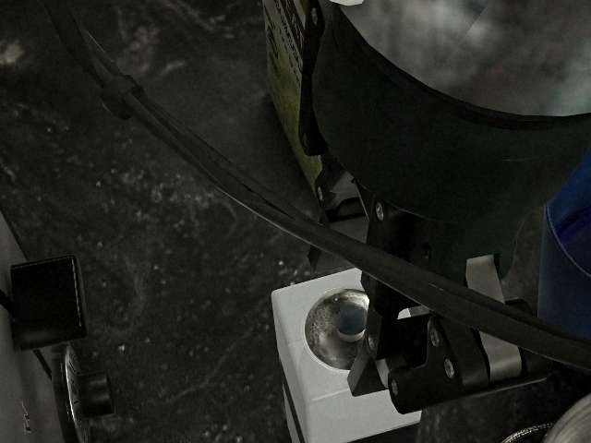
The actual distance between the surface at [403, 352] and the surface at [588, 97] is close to 13.6 centimetres.
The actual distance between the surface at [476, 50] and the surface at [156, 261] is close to 39.6 centimetres.
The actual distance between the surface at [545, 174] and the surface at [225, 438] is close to 31.8 centimetres.
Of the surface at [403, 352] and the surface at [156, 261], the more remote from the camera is the surface at [156, 261].
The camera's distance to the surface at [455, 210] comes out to 29.7 centimetres.
